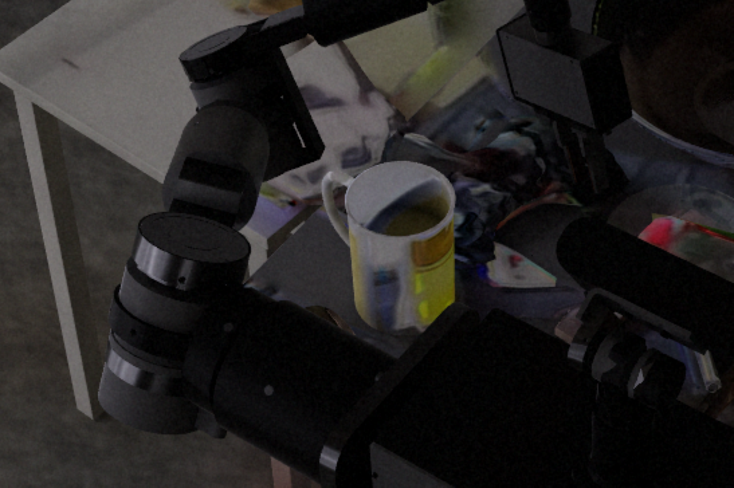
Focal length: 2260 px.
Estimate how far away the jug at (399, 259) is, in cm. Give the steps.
Actual size ≈ 18.6 cm
Edge pixels: (383, 163), (412, 334)
Size in the image = √((412 - 383)² + (334 - 163)²) = 173 px
Depth = focal length · actual size / size in the image = 2260 · 18.6 / 173 = 243.0 cm
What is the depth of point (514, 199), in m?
2.517
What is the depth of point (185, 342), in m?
1.865
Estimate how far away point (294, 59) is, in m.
2.749
